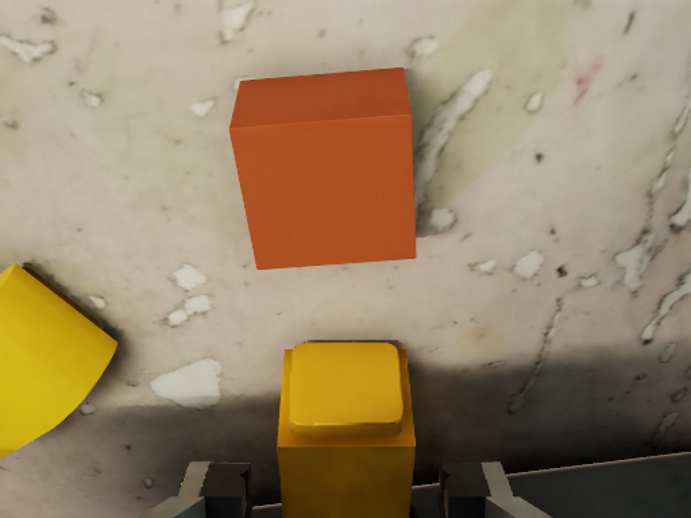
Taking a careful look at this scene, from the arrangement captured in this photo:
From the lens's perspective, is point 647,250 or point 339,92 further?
point 647,250

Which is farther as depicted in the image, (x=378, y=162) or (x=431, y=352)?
(x=431, y=352)

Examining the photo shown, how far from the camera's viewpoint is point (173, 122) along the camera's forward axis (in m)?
0.16

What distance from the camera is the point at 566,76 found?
153 millimetres

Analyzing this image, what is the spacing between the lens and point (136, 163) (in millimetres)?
164

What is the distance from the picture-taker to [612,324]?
0.19 metres

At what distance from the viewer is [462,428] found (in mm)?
219

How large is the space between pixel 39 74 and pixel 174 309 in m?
0.07

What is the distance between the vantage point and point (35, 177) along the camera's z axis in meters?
0.17

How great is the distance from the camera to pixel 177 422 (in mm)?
216

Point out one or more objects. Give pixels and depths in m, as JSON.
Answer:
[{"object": "orange toy brick", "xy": [346, 130], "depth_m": 0.132}, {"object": "yellow toy brick", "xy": [350, 440], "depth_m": 0.175}]

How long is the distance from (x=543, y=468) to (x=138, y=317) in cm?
12.8

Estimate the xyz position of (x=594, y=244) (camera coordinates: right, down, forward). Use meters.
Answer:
(0.058, -0.003, 0.179)

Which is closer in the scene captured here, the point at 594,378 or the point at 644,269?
the point at 644,269

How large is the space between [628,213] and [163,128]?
104mm

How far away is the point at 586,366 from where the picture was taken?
0.20 m

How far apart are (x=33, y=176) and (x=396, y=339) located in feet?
0.31

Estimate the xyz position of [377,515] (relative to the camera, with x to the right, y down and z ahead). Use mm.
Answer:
(8, 64, 191)
